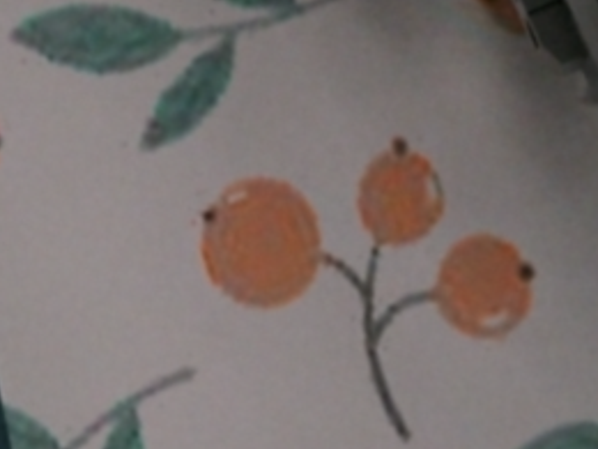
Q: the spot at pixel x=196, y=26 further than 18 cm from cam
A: yes
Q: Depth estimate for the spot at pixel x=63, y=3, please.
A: 35.9 cm
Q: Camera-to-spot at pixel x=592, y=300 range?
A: 31.8 cm
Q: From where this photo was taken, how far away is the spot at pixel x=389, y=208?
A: 33.1 cm
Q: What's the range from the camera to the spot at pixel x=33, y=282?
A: 34.3 cm
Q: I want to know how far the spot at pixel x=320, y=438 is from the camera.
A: 32.2 cm
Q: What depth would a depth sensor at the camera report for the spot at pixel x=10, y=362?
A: 34.0 cm
